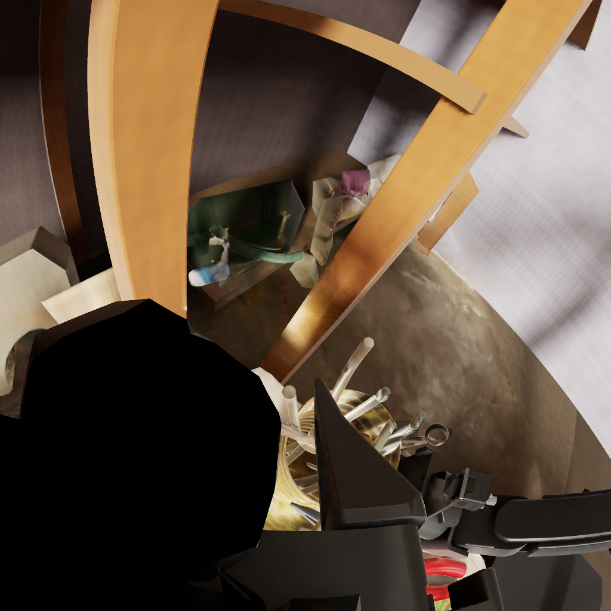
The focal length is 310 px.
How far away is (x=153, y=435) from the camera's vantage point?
20mm

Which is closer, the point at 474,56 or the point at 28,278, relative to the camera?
the point at 474,56

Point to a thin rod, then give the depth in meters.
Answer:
(289, 390), 0.121 meters

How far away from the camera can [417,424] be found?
19.2 cm

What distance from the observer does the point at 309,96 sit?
0.871m

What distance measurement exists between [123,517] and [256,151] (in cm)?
105.6

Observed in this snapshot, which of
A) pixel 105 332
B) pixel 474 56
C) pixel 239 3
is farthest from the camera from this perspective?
pixel 239 3

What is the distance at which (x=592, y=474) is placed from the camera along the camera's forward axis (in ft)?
2.686

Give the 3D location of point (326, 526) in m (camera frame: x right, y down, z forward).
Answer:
(0.007, 0.070, 0.081)

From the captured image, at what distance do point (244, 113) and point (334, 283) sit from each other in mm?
680

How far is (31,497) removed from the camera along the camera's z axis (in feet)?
0.033

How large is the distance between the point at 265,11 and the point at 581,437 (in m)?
1.740

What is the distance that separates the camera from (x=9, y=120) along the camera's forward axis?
1.005ft

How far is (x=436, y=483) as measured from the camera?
0.224 metres

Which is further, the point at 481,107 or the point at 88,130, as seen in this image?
the point at 88,130

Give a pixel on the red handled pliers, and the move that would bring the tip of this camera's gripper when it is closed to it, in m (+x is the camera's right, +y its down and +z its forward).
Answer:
(446, 565), offset (0.182, 0.282, 0.126)

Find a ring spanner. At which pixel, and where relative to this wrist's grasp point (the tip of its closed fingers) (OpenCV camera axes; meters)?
(416, 441), offset (0.094, 0.067, 0.076)

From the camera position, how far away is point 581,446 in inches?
35.11

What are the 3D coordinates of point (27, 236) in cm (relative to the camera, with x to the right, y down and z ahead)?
(-39.3, -9.7, 30.6)

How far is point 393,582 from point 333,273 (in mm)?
344
